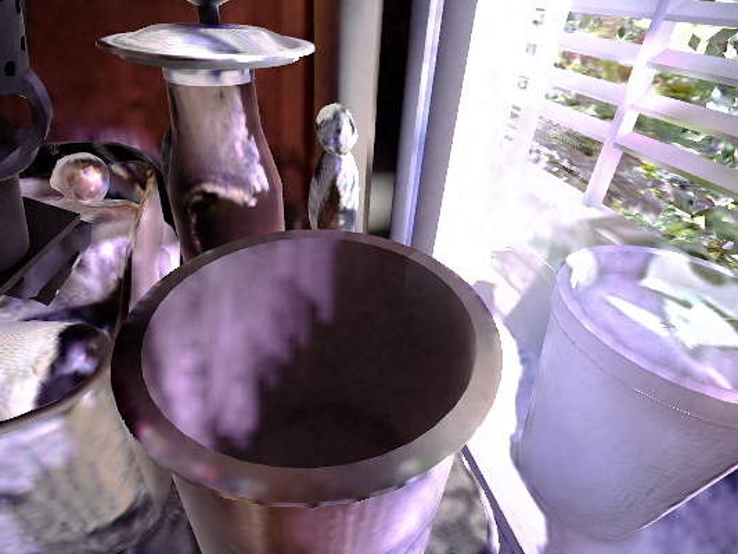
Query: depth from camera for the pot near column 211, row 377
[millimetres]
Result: 281 mm
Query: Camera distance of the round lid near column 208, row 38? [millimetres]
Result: 323 mm
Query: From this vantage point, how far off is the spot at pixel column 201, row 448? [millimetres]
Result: 149 mm
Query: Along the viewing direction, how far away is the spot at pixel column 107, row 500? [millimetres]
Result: 240 mm
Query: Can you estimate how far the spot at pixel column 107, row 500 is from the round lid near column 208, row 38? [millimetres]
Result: 330 mm
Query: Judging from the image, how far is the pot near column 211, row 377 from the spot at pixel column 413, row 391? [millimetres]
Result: 145 mm
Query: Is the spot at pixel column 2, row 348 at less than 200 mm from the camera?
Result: No
